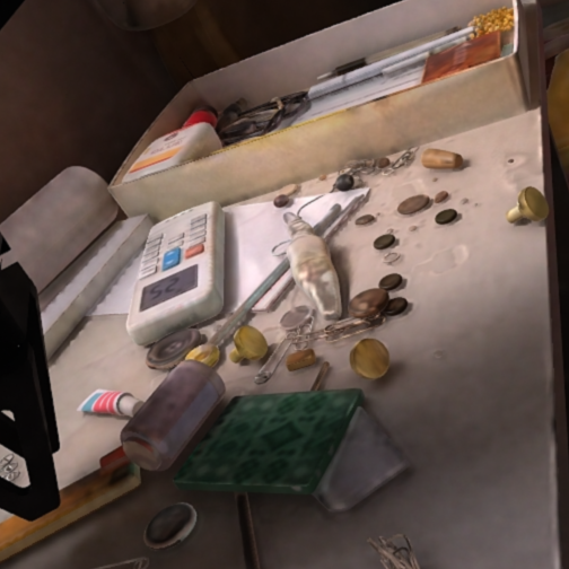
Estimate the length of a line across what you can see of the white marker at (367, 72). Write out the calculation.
Real span ≈ 10.9 cm
Endpoints: (305, 96), (425, 50)
Span in the image = √((425 - 305)² + (96 - 50)²) = 129 px
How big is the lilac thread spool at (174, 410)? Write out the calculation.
Real span ≈ 5.3 cm
Endpoints: (134, 463), (208, 366)
Span in the image = √((208 - 134)² + (463 - 366)²) = 122 px
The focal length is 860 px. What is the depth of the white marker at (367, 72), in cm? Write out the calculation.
Distance from the camera = focal length · real span / span in the image = 860 · 10.9 / 129 = 72.7 cm
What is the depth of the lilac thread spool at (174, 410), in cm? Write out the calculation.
Distance from the camera = focal length · real span / span in the image = 860 · 5.3 / 122 = 37.4 cm
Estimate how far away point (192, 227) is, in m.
0.562
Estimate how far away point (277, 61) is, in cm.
78.4
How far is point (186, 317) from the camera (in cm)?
47.8
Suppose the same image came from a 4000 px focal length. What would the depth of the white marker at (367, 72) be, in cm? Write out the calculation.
Distance from the camera = focal length · real span / span in the image = 4000 · 10.9 / 129 = 338.0 cm
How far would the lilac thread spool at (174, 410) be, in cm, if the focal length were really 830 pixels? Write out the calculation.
Distance from the camera = focal length · real span / span in the image = 830 · 5.3 / 122 = 36.1 cm
